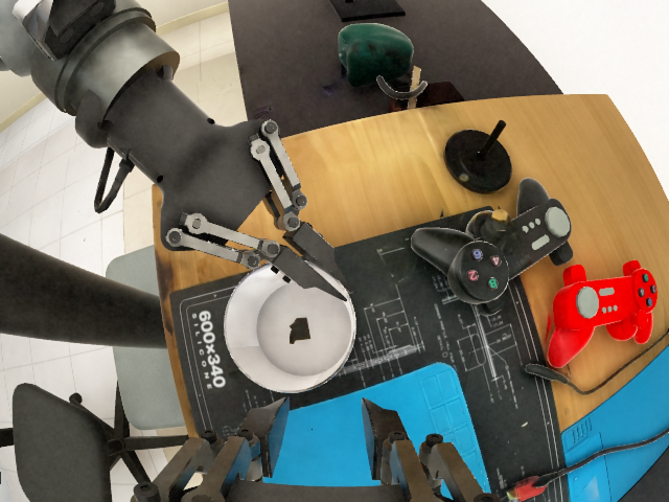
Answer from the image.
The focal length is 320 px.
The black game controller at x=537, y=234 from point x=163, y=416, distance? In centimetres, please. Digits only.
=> 97.2
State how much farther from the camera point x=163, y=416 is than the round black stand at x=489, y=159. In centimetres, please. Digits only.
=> 43.7
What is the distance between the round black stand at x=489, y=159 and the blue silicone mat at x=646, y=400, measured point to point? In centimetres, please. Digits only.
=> 36.1
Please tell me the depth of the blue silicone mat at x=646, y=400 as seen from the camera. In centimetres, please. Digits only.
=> 22.6
